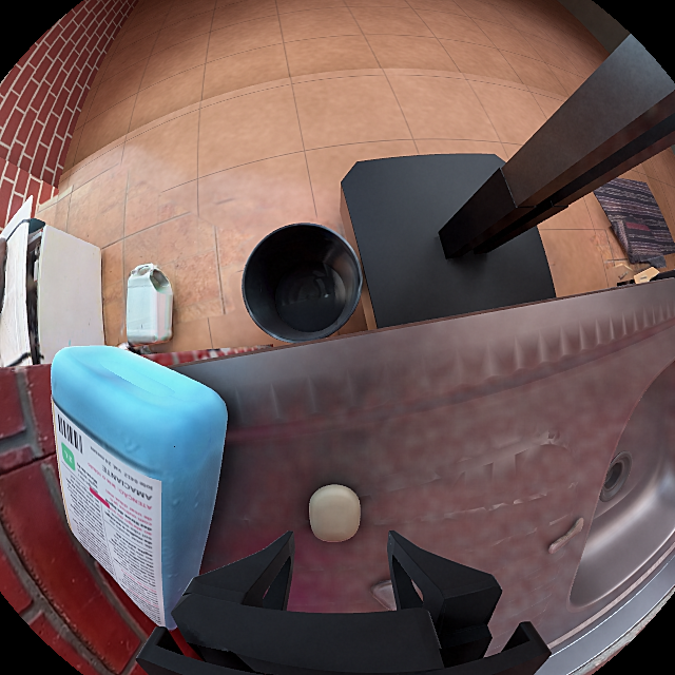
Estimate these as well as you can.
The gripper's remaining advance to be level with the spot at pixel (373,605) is 0.027 m.
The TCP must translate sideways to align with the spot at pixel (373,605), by 0.026 m to the right.
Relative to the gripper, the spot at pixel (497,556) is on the right.
